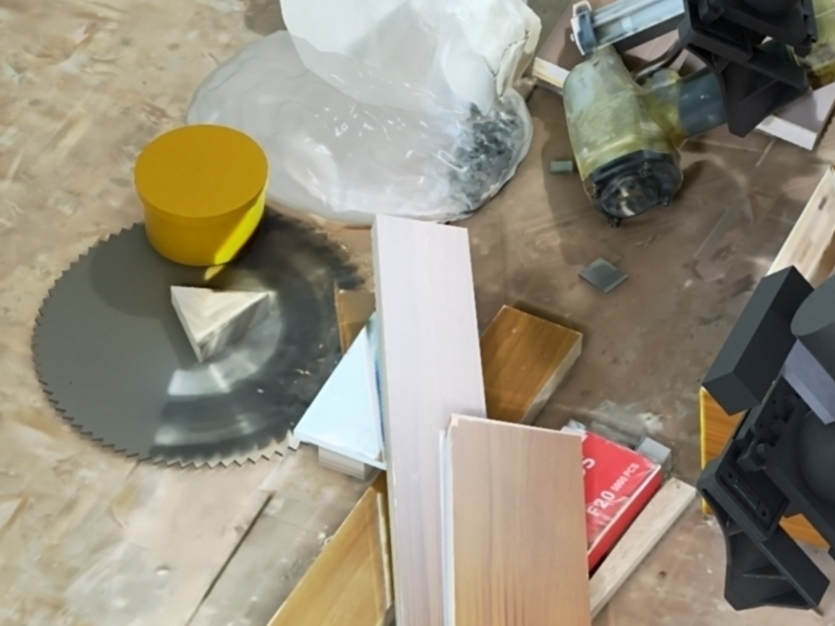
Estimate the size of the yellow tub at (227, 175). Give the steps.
True span ≈ 10.1 cm
Edge pixels: (201, 124), (201, 265)
Apparent span = 265 - 124 = 141 px
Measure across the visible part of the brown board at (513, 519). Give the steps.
True span ≈ 9.2 cm
Edge pixels: (446, 520), (585, 518)
Apparent span = √((585 - 446)² + (520 - 518)²) = 139 px
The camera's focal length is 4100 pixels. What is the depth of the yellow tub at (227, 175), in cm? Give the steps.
Depth = focal length × true span / apparent span = 4100 × 10.1 / 141 = 293.7 cm
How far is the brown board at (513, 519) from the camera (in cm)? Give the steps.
Depth = focal length × true span / apparent span = 4100 × 9.2 / 139 = 271.4 cm
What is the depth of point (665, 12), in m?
2.931
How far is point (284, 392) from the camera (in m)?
2.743
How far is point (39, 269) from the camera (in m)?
2.831
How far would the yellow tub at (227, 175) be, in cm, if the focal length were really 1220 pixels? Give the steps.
Depth = focal length × true span / apparent span = 1220 × 10.1 / 141 = 87.4 cm
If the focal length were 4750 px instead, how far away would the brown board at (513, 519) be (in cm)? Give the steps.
Depth = focal length × true span / apparent span = 4750 × 9.2 / 139 = 314.4 cm
